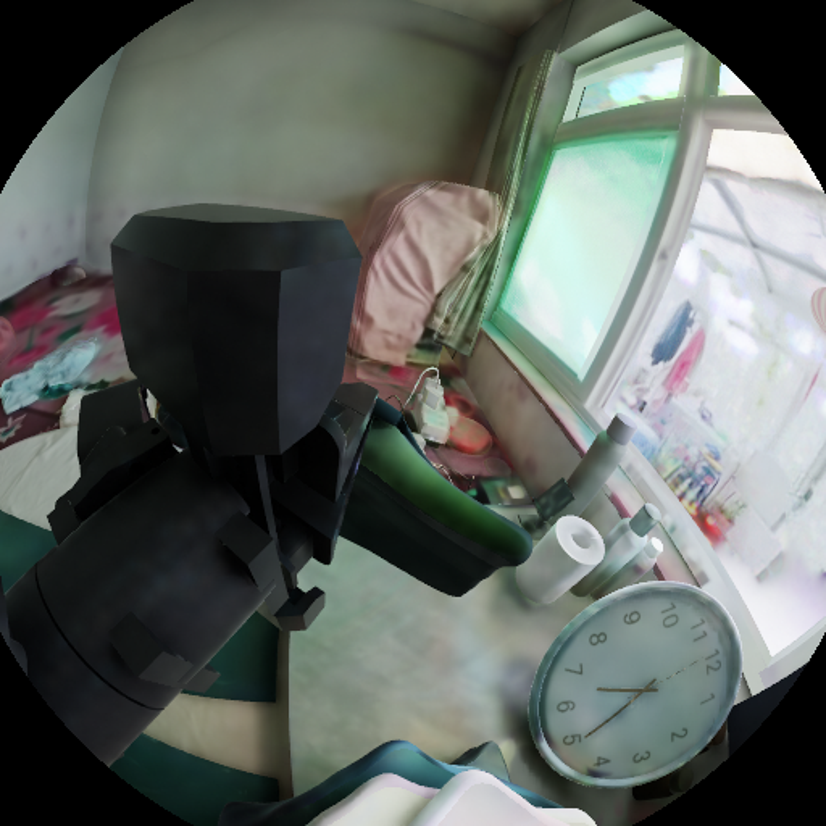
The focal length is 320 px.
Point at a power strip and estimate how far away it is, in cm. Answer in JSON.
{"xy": [426, 417], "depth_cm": 87.4}
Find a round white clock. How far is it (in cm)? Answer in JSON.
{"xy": [592, 699], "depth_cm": 25.0}
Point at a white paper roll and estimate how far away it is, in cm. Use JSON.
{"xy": [550, 573], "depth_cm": 42.1}
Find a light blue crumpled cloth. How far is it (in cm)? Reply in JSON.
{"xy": [79, 350], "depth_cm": 70.2}
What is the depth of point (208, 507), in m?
0.069
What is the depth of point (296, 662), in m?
0.296
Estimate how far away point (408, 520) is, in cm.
20.2
